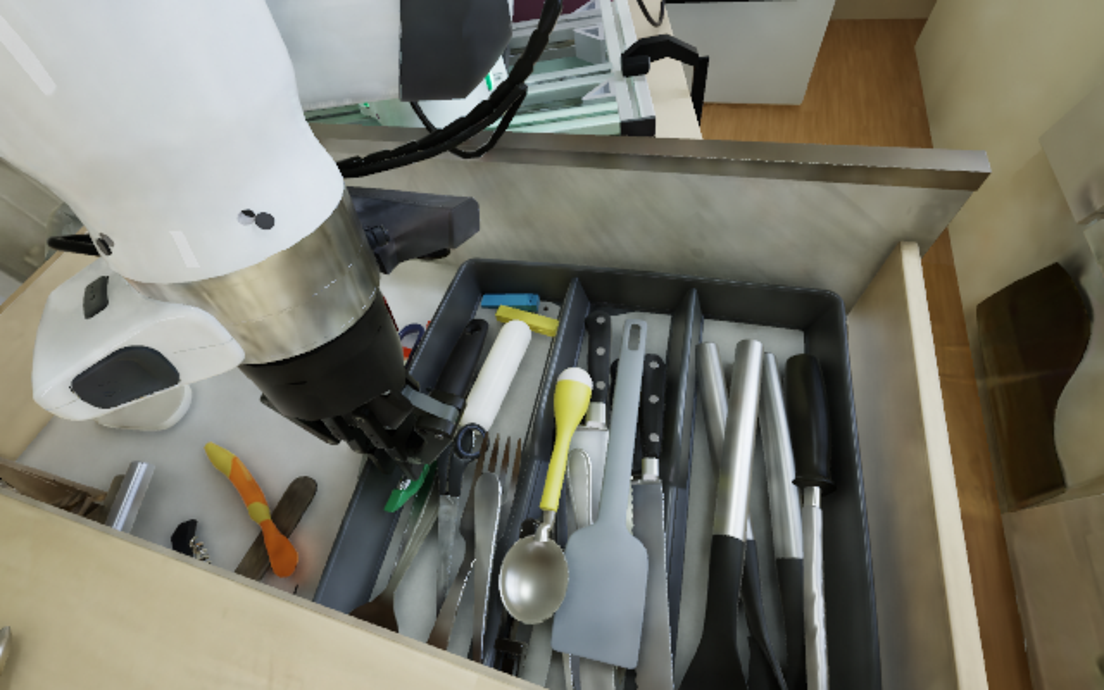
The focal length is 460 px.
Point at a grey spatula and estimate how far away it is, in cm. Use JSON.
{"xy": [582, 616], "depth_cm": 29.8}
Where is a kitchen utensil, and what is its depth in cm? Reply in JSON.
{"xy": [778, 475], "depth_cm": 32.7}
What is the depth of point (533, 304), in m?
0.448
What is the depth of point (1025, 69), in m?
1.083
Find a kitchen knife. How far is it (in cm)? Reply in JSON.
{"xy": [652, 647], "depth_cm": 28.9}
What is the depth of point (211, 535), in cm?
39.4
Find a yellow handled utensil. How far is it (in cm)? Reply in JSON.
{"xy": [540, 594], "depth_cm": 31.0}
